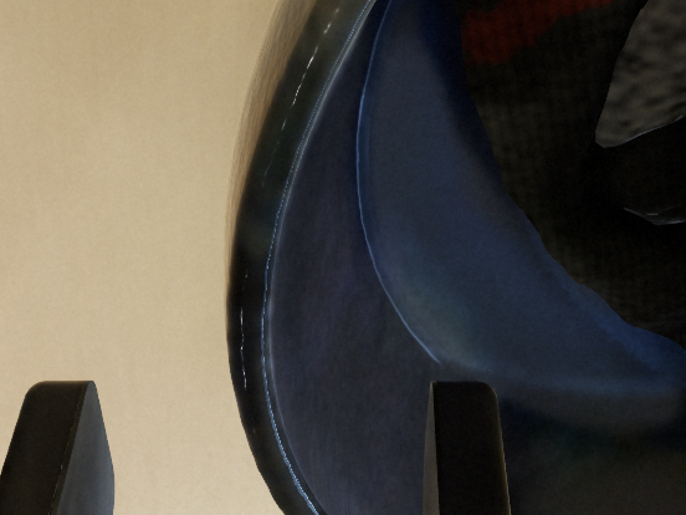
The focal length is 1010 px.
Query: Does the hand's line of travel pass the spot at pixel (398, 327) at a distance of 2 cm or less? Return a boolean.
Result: false
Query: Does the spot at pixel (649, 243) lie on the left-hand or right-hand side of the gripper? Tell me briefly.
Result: The answer is right.
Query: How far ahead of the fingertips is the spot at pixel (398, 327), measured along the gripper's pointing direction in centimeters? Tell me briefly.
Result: 4.6 cm along the approach axis.
